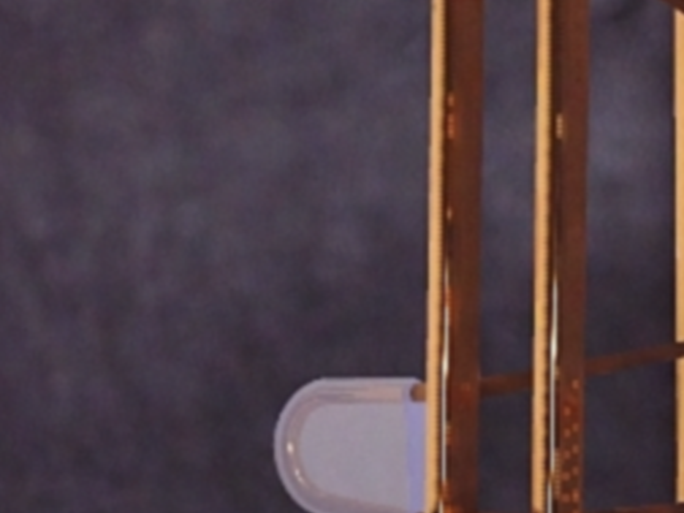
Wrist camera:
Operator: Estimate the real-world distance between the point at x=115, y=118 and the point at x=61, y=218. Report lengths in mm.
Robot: 39
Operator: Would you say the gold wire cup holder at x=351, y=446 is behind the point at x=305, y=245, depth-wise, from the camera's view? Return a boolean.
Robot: False
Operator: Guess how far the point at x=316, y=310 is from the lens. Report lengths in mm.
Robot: 360
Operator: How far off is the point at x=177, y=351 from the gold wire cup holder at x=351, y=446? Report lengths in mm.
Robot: 232
